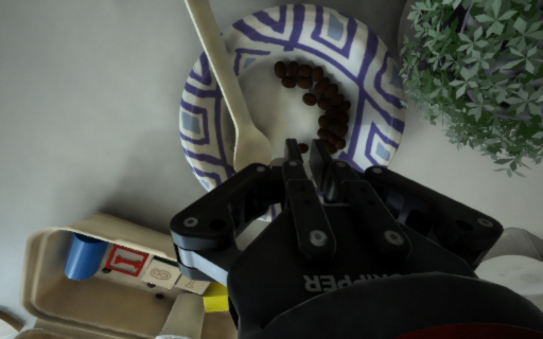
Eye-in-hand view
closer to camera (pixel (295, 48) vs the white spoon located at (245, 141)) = pixel (295, 48)
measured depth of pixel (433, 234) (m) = 0.100
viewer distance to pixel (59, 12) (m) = 0.145
